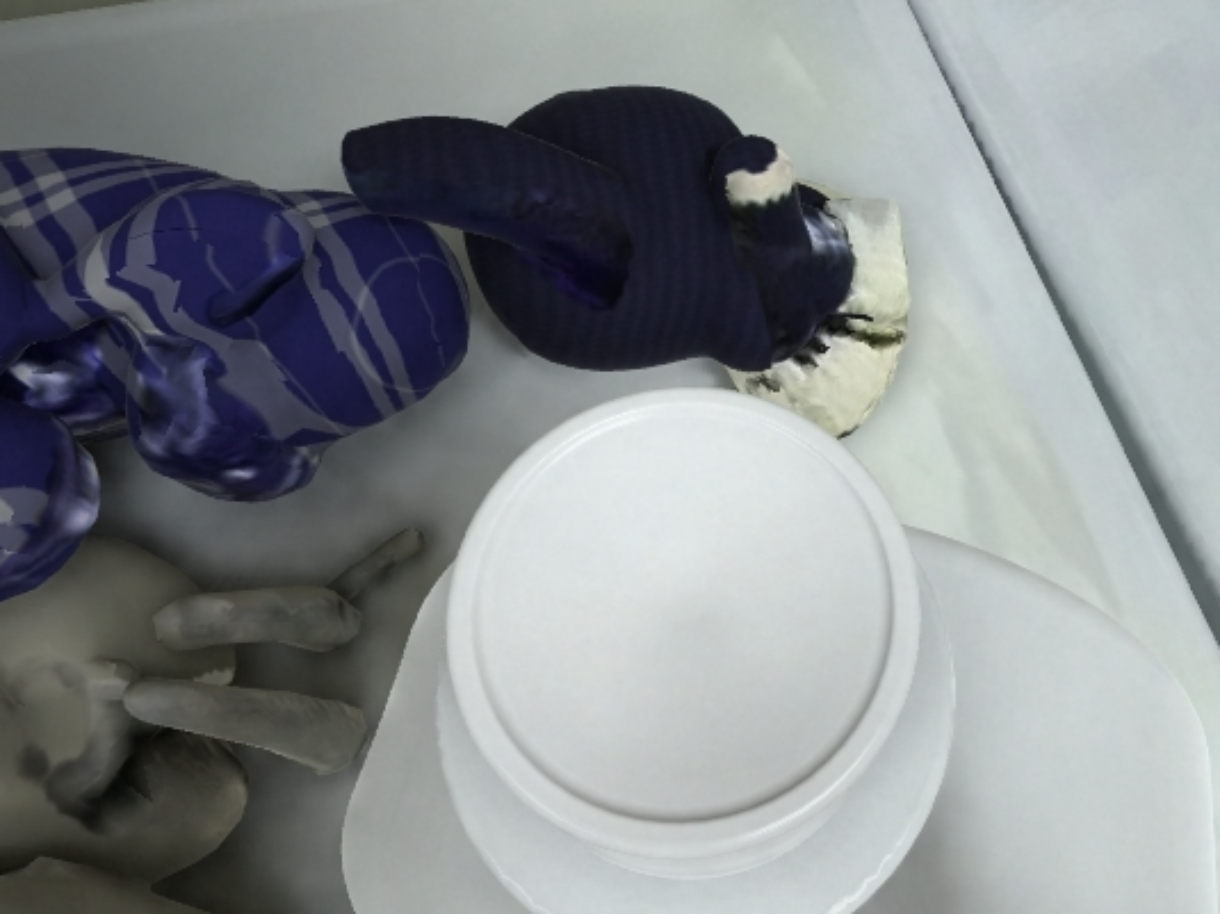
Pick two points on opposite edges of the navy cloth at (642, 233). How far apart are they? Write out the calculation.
True size ≈ 24.3 cm
Endpoints: (342, 153), (909, 305)
Apparent size = √((909 − 342)² + (305 − 153)²) = 587 px
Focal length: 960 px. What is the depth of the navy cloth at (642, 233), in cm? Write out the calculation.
Depth = focal length × true size / apparent size = 960 × 24.3 / 587 = 39.7 cm
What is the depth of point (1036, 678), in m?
0.15
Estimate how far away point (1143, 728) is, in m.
0.16
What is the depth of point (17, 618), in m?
0.30
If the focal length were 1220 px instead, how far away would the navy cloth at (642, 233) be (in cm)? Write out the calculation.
Depth = focal length × true size / apparent size = 1220 × 24.3 / 587 = 50.5 cm
